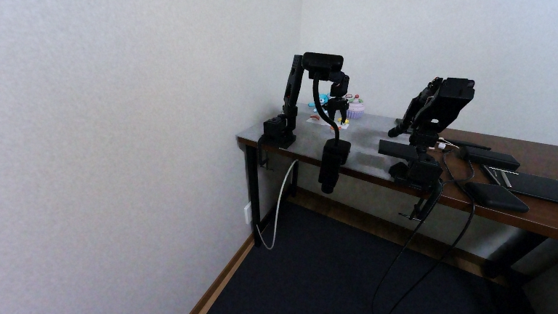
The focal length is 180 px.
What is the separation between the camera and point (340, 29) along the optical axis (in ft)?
2.695

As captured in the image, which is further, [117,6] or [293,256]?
[293,256]

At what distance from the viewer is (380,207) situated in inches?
44.12

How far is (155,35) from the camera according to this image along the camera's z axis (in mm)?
370

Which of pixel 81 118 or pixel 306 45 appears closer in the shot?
pixel 81 118

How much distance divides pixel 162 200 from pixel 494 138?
1.185 meters

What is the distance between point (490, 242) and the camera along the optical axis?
89.1 cm

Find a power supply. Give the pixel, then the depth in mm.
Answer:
(505, 158), 489 mm

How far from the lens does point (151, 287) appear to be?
0.528 metres

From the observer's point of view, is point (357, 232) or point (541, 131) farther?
point (357, 232)

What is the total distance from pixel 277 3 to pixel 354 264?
1286 millimetres

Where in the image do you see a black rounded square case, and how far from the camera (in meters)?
(487, 198), 0.368 meters

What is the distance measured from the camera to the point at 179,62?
42.5cm

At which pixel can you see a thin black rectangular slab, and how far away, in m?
(518, 187), 0.415 m

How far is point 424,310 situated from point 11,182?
134.9 cm

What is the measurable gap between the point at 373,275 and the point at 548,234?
2.417ft

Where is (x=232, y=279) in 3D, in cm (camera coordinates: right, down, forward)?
(-23.6, 61.6, 88.1)

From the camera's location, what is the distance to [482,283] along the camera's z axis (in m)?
0.885

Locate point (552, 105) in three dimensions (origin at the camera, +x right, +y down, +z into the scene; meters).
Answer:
(0.954, -0.179, 0.611)

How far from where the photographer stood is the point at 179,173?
509mm
